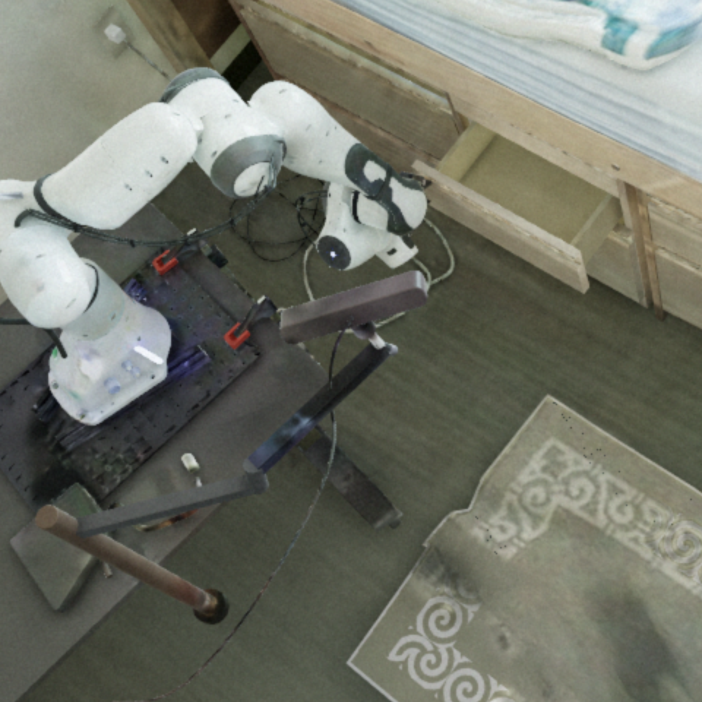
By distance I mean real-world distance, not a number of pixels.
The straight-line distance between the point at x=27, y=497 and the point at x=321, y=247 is 0.64 m.
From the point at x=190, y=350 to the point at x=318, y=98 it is 1.06 m.
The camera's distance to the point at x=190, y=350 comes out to 2.15 m.
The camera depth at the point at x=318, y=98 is 3.00 m.
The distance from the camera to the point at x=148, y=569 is 1.75 m.
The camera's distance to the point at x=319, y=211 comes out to 3.09 m.
